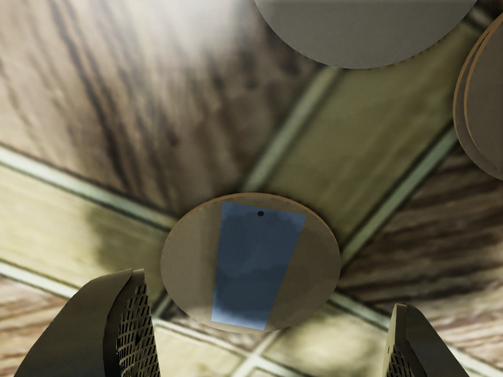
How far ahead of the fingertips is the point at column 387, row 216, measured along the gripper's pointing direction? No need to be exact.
roughly 0.02 m
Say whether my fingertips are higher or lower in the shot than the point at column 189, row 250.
lower
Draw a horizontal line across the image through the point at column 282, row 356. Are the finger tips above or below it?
above
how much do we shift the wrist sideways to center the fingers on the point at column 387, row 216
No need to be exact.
right by 0.03 m
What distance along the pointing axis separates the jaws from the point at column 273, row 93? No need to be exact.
roughly 0.02 m
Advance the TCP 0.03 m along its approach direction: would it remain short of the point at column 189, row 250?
no
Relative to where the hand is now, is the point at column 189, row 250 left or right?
left
